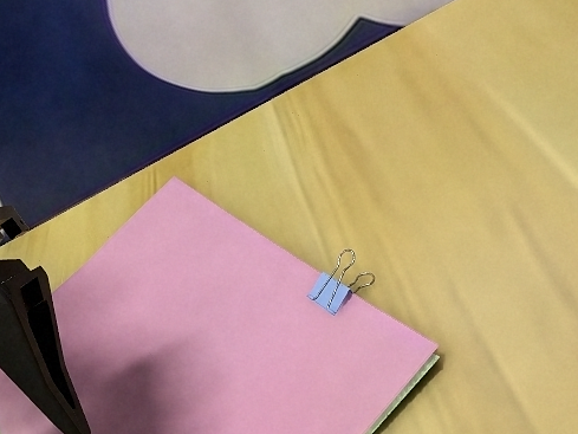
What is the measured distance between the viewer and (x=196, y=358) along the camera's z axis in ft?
1.266

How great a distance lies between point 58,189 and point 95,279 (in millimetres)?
136

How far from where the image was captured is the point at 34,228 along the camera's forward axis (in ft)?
2.007

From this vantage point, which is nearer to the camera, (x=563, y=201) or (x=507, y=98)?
(x=563, y=201)

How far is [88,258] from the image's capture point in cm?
53.2

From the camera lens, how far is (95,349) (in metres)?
0.437

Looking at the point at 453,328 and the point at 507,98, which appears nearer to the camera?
the point at 453,328

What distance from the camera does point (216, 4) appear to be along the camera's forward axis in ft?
1.720

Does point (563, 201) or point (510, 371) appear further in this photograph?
point (563, 201)

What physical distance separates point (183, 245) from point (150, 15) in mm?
184

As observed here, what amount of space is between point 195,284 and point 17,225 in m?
0.168

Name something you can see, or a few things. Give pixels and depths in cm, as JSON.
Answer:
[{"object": "blue binder clip", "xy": [329, 299], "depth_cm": 36.2}, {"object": "light green paper sheet", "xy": [396, 400], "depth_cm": 30.5}]

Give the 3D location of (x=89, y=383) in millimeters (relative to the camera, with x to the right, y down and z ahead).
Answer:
(-128, 107, 415)

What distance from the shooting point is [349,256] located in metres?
0.400

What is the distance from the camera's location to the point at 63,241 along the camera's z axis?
0.570 m

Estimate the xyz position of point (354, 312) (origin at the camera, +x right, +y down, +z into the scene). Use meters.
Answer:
(0.034, 0.051, 0.350)

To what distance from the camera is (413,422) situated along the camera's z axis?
30.2cm

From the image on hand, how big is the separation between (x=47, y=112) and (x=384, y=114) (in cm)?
28.0
